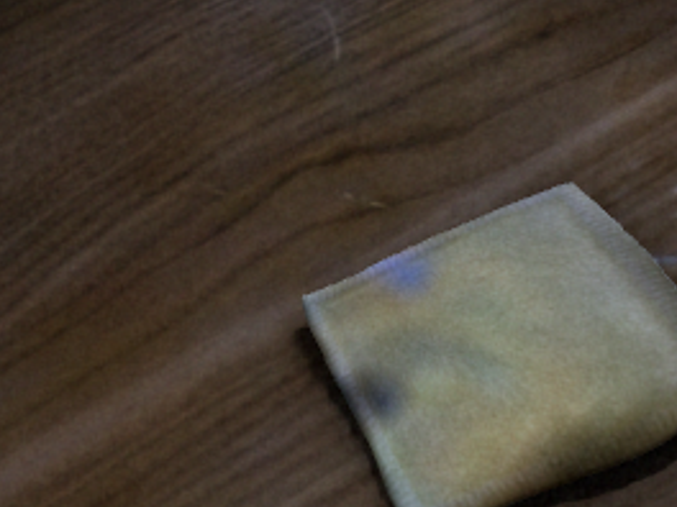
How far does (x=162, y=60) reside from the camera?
1350mm

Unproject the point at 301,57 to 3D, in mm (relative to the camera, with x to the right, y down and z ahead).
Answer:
(-11, -60, 1348)

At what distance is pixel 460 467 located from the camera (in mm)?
1274

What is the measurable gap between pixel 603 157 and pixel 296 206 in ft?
0.307

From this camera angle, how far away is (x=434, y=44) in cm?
134.8

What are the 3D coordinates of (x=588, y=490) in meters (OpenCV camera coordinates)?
(0.072, 0.068, 1.279)

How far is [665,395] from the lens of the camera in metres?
1.274

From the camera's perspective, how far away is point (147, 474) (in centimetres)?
128.6

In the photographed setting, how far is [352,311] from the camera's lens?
129.0 centimetres

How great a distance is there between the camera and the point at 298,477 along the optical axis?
128.4 centimetres

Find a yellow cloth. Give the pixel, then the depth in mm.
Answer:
(593,370), 1277 mm

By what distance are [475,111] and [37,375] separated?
0.156m

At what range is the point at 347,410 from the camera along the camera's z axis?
129.3 cm

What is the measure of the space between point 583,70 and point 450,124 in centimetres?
4.4

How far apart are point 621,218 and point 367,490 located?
116 millimetres
